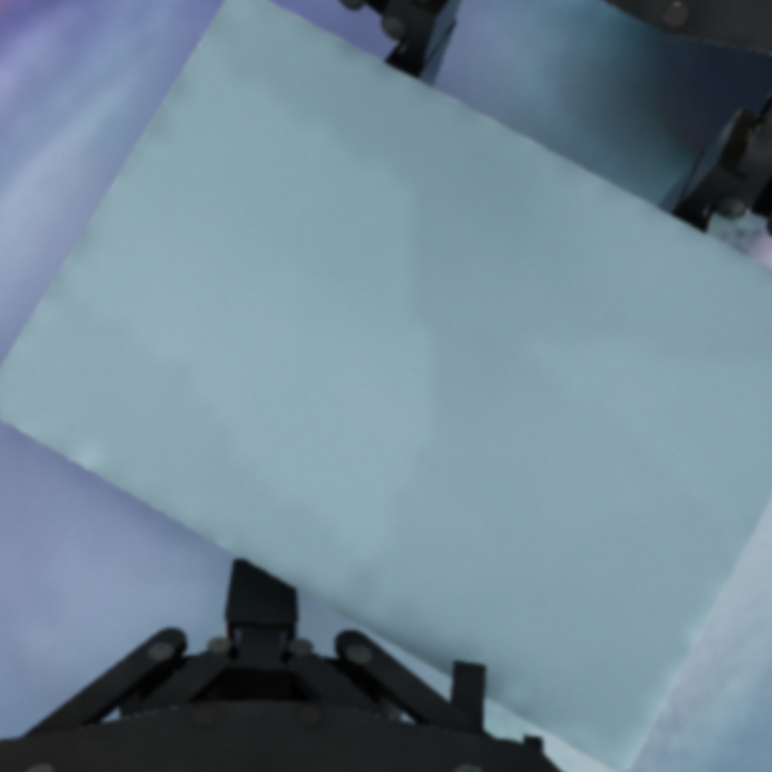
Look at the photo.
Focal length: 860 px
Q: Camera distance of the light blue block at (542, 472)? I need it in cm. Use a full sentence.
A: Relative to the camera, the light blue block at (542, 472) sits at a depth of 15.7 centimeters.
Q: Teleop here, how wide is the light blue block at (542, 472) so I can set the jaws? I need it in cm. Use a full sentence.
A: To grasp the light blue block at (542, 472), the gripper must open about 9.5 centimeters.
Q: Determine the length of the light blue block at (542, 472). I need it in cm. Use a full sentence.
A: The true length of the light blue block at (542, 472), not its pixel size, is 13.4 centimeters.
